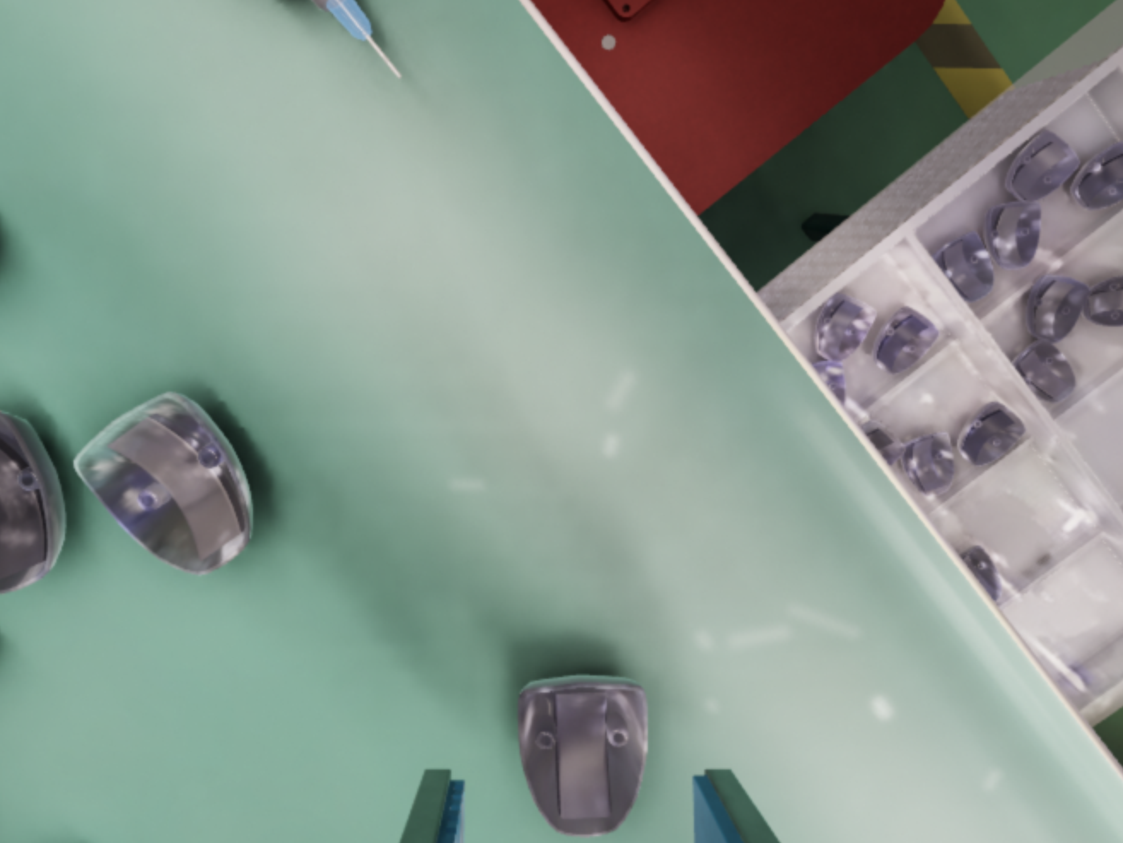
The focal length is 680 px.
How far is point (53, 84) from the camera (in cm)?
17.1
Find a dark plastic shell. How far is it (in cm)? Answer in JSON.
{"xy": [563, 744], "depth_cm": 19.1}
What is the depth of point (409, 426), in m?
0.184
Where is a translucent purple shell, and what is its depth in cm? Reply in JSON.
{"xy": [908, 336], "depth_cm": 47.1}
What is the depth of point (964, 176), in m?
0.436
